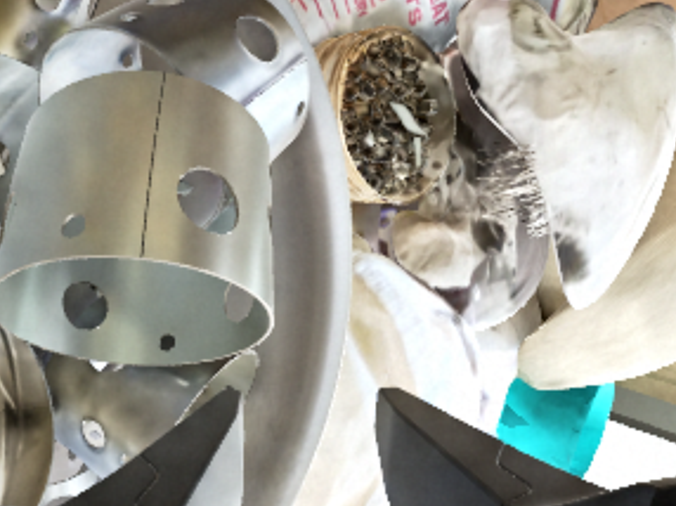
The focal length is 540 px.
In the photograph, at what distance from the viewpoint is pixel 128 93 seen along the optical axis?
164 millimetres

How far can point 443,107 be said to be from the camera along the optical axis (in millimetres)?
958

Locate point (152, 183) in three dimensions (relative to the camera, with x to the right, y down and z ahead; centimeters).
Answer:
(-5.3, -2.1, 15.0)

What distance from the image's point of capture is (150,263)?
0.245m

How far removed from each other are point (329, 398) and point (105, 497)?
0.821 ft

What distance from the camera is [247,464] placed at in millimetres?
294

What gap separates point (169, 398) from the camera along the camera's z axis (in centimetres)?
22.2

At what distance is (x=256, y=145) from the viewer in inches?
7.61

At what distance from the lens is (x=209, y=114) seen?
17.5cm

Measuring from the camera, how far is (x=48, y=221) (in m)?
0.140

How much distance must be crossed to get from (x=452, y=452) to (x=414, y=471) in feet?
0.042

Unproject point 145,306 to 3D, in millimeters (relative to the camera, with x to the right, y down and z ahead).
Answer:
(-87, 23, 235)

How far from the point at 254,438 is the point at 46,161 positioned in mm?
206
